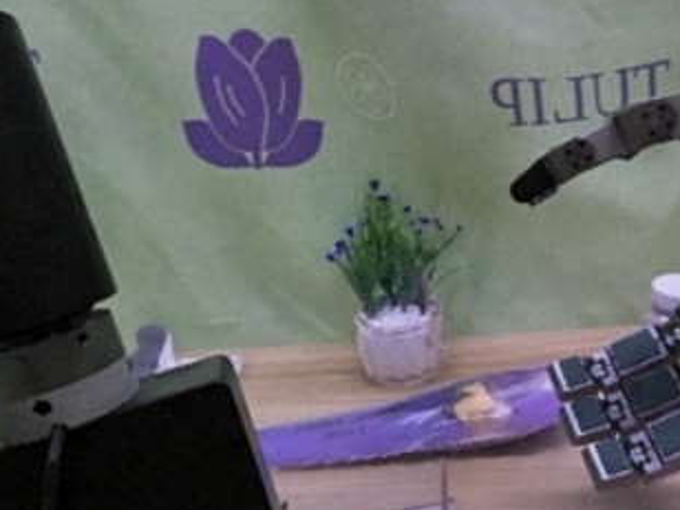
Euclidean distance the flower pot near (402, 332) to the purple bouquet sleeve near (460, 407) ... 11.4 centimetres
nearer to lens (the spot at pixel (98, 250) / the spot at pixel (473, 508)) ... The spot at pixel (98, 250)
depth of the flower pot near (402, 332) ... 61.1 centimetres
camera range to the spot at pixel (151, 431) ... 21.7 centimetres
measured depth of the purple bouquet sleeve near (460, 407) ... 51.9 centimetres
